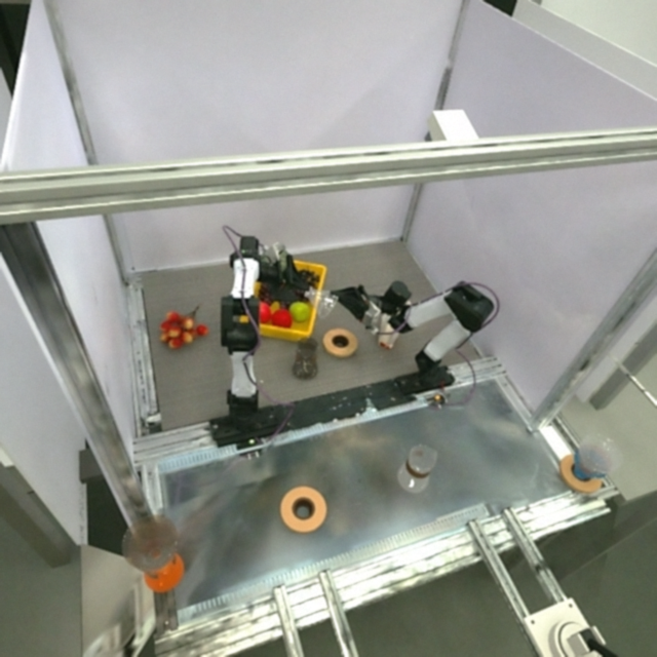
Question: So how far away from us is the colourless carafe at (418, 469) in this picture in cm? A rough figure will do. Use a full sentence.
Answer: In this image, the depth of the colourless carafe at (418, 469) is roughly 129 cm.

Question: I want to know how far point (200, 633) is from the camera. In cm, please. A rough figure will do. Tell me briefly.
Answer: The camera depth at point (200, 633) is 110 cm.

Question: How far into the scene is the wooden ring stand at (348, 343), counting from the camera in cm? A rough figure will do. Use a full sentence.
Answer: In this image, the depth of the wooden ring stand at (348, 343) is roughly 170 cm.

Question: Which one is closer up, point (47, 576) or the clear dripper at (318, 299)? Use a full sentence.
Answer: For point (47, 576) versus the clear dripper at (318, 299), closer to the camera is point (47, 576).

